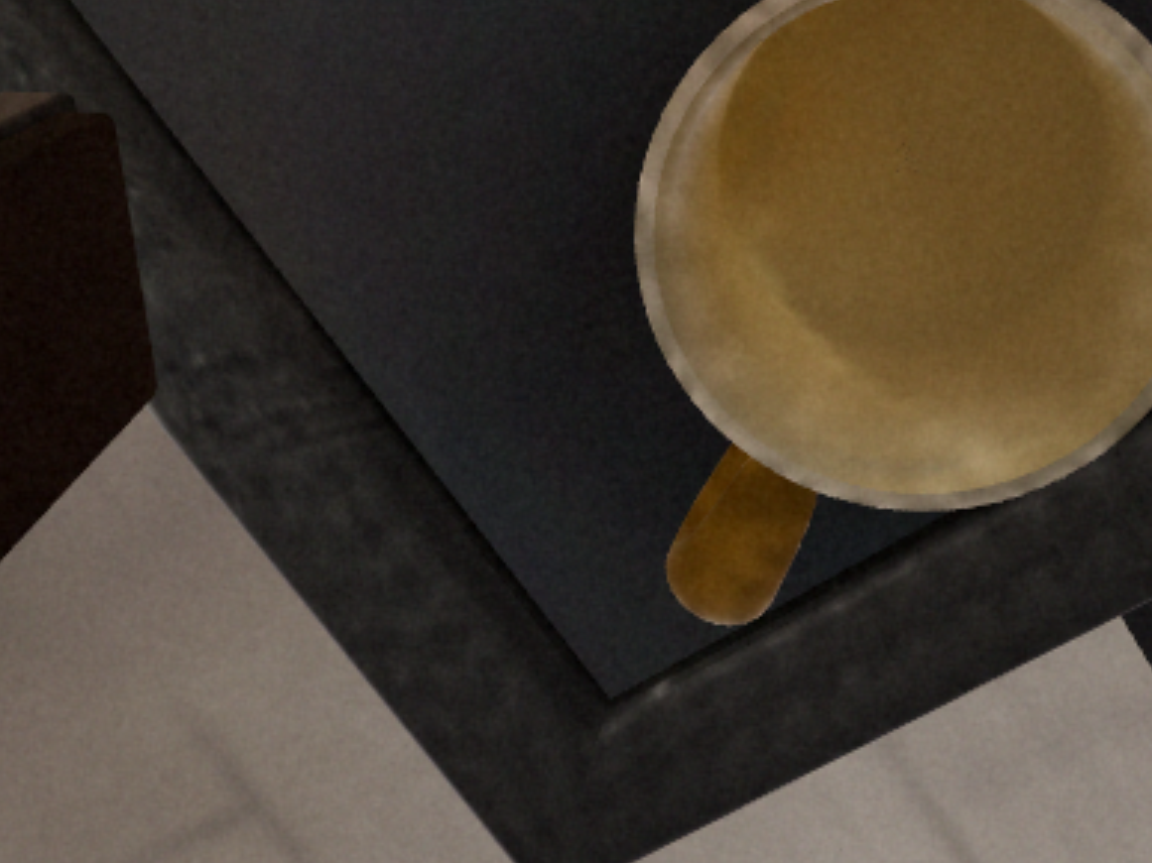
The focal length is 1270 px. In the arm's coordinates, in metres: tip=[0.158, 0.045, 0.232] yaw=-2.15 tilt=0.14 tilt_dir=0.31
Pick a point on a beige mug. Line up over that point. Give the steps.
Beige mug: pixel (912, 120)
Going straight down, the gripper lands at: (817, 17)
Gap right in the picture ≈ 0.021 m
Gap up in the picture ≈ -0.022 m
Picture right, in the arm's axes = (cos(yaw), sin(yaw)) = (cos(-2.15), sin(-2.15)) = (-0.547, -0.837)
Picture up, in the arm's axes = (-sin(yaw), cos(yaw)) = (0.837, -0.547)
Move = gap right × picture right + gap up × picture up = 0.021 × (-0.547, -0.837) + (-0.022) × (0.837, -0.547) = (-0.030, -0.006) m
New position = tip + move = (0.158, 0.045) + (-0.030, -0.006) = (0.128, 0.039) m
Distance to move = √((-0.030)² + (-0.006)²) = 0.031 m
Lined up to begin with (within 0.02 m)? 0.031 ≥ 0.02, so no
